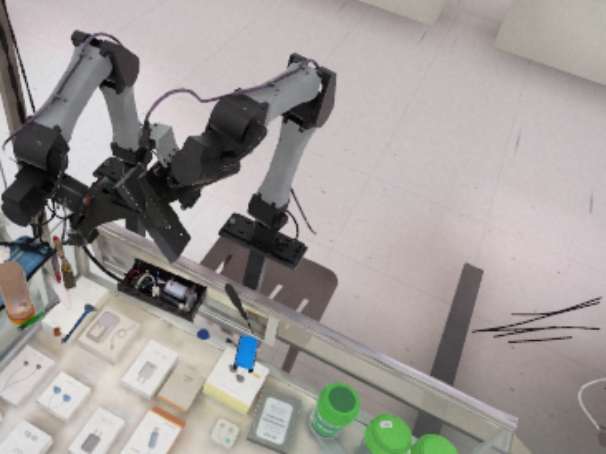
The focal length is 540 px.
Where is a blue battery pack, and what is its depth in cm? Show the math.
Position in the image: (249, 363)
Edge pixels: (237, 367), (243, 334)
Span in the image = √((243 − 237)² + (367 − 334)²) = 34 px
Actual span ≈ 7.2 cm
Distance = focal length × actual span / span in the image = 540 × 7.2 / 34 = 114.4 cm
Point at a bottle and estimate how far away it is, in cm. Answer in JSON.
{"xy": [17, 302], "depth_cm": 105.2}
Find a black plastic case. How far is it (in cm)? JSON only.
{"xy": [158, 234], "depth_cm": 100.6}
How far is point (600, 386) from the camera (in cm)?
208.6
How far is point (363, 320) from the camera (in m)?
2.148
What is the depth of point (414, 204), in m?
2.645
